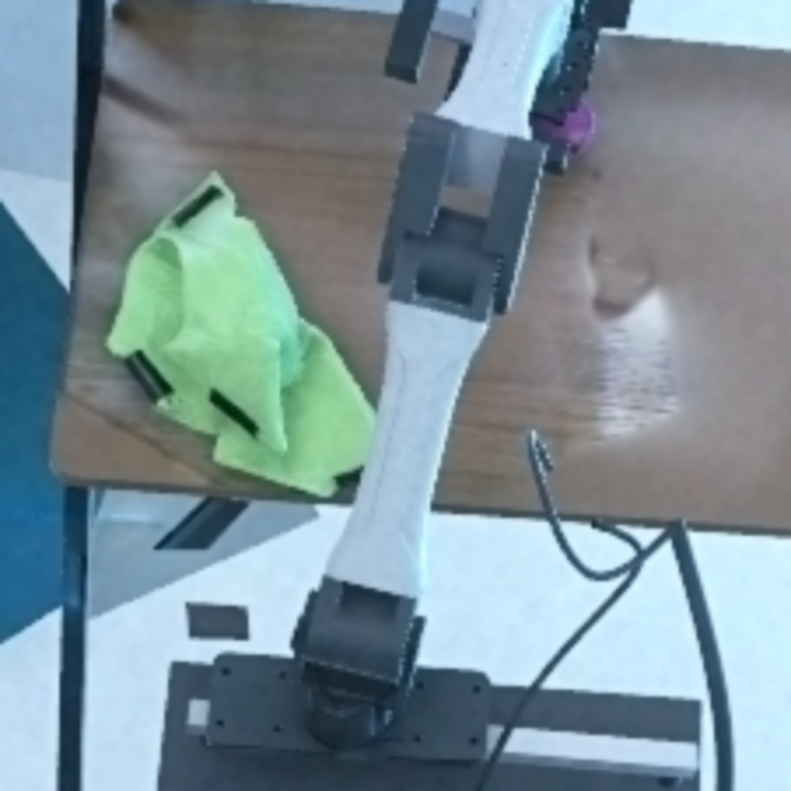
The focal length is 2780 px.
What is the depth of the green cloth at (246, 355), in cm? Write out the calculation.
Actual size ≈ 12.5 cm
Edges: (163, 416), (298, 318)
Apparent size = √((298 − 163)² + (416 − 318)²) = 167 px
Depth = focal length × actual size / apparent size = 2780 × 12.5 / 167 = 208.1 cm
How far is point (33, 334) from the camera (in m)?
2.899
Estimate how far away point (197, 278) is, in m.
2.090
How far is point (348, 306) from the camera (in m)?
2.158
